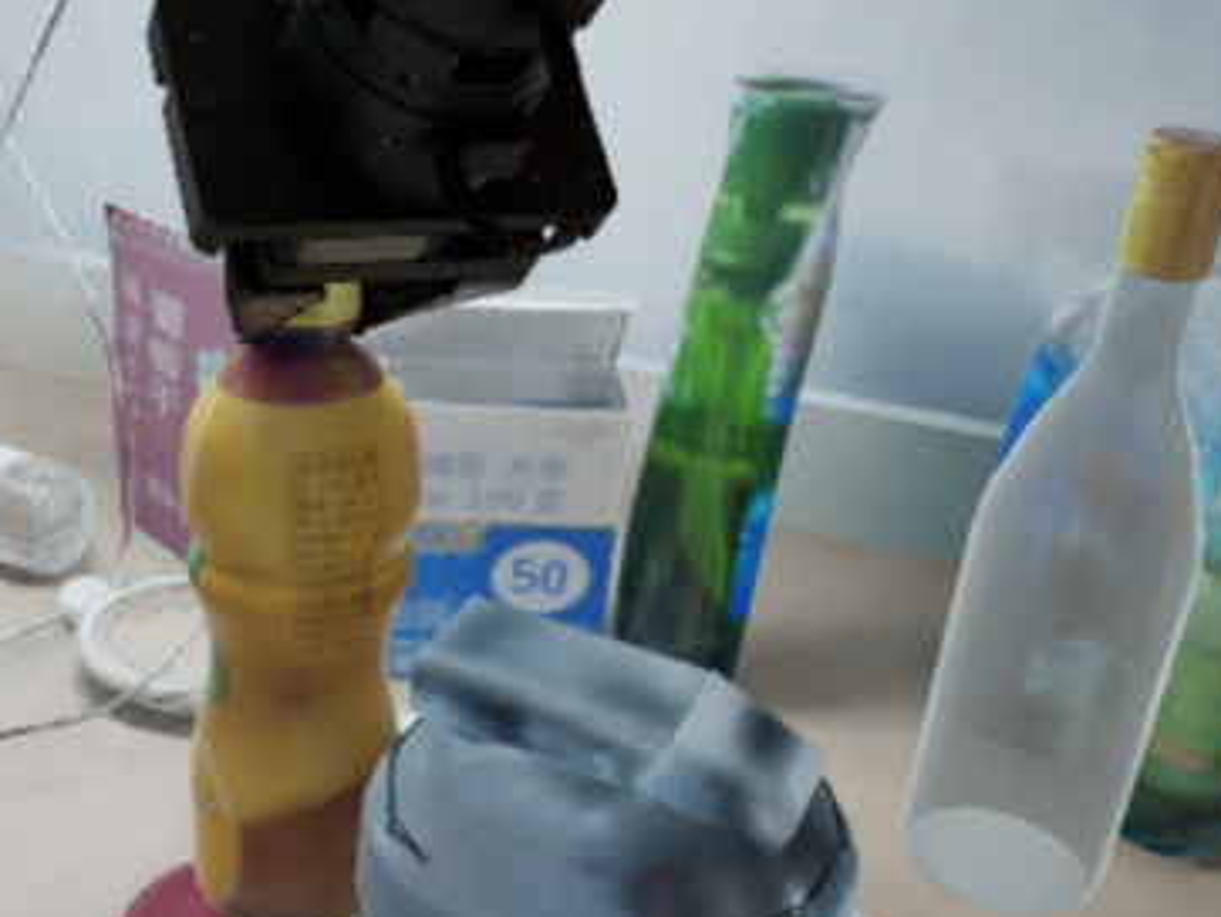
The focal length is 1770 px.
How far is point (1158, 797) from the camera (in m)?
0.658
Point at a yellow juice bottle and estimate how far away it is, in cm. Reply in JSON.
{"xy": [301, 608], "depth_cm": 48.8}
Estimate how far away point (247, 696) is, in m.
0.511
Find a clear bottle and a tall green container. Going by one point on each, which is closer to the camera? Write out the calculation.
Clear bottle: pixel (993, 756), depth ≈ 60.0 cm
Tall green container: pixel (767, 261), depth ≈ 66.4 cm
Comparison: 60.0 < 66.4
Closer: clear bottle
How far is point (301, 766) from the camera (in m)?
0.514
